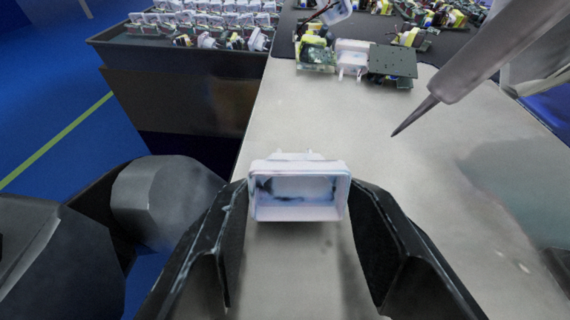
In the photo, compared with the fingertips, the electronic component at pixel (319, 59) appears higher.
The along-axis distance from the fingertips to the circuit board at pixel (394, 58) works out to 151 mm.
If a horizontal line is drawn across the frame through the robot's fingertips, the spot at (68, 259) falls below it.
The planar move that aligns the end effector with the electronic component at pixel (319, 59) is 29 mm to the right and 44 mm up.
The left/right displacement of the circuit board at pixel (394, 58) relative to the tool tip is 104 mm to the right.
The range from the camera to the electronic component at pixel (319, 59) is 215 mm.
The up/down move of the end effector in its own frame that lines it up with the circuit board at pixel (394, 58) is 45 mm up.
